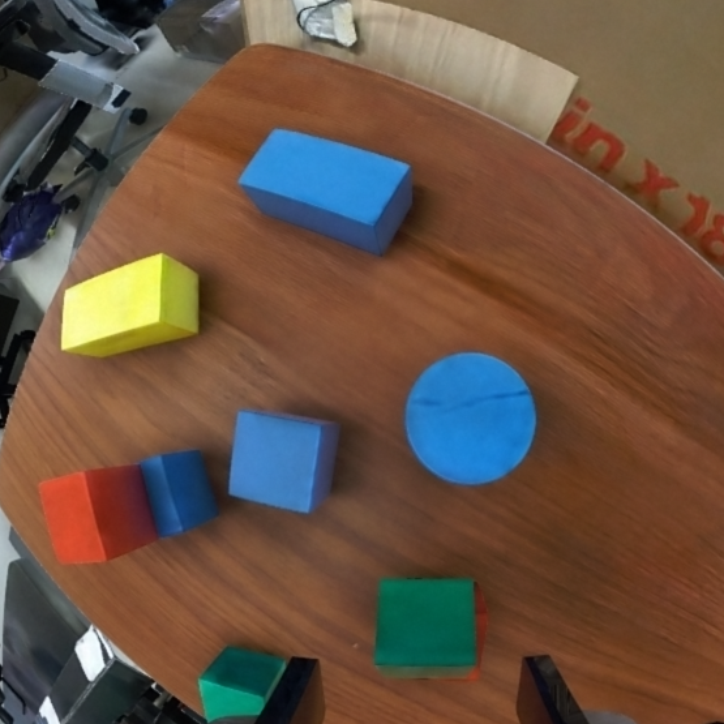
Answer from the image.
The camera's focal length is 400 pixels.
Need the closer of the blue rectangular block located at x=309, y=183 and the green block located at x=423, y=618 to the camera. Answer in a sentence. Of the blue rectangular block located at x=309, y=183 and the green block located at x=423, y=618, nearest the camera position is the green block.
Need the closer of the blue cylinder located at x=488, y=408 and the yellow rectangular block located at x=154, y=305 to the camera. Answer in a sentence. Of the blue cylinder located at x=488, y=408 and the yellow rectangular block located at x=154, y=305, nearest the camera position is the blue cylinder.
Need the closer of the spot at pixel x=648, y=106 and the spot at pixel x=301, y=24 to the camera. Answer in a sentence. Of the spot at pixel x=648, y=106 and the spot at pixel x=301, y=24, nearest the camera position is the spot at pixel x=648, y=106.
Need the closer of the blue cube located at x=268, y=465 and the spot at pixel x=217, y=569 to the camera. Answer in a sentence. Of the blue cube located at x=268, y=465 and the spot at pixel x=217, y=569, nearest the camera position is the blue cube located at x=268, y=465.
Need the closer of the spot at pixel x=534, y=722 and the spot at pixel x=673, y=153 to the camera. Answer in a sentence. Of the spot at pixel x=534, y=722 and the spot at pixel x=673, y=153, nearest the camera position is the spot at pixel x=534, y=722.
